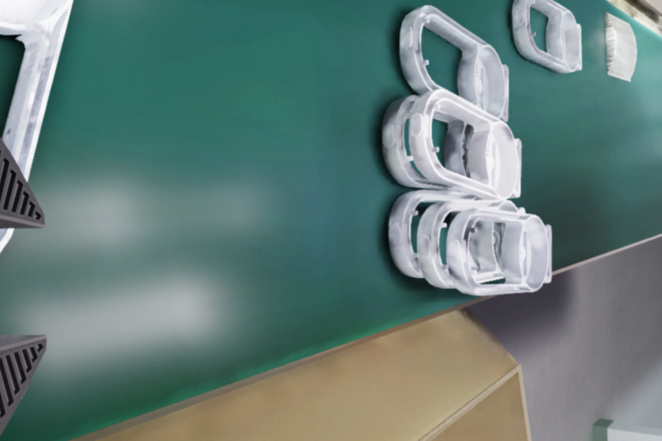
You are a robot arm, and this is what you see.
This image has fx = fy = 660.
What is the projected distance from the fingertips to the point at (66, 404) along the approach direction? Around 78mm forward.
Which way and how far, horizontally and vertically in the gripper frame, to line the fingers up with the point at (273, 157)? Shift 76mm right and 69mm up.
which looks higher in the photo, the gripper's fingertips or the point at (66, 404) In the photo, the gripper's fingertips appear higher than the point at (66, 404).
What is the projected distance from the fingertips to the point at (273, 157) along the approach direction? Around 180mm forward.
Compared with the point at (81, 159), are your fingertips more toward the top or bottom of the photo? The fingertips are closer to the bottom edge than the point at (81, 159).
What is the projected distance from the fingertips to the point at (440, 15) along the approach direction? Around 306mm forward.
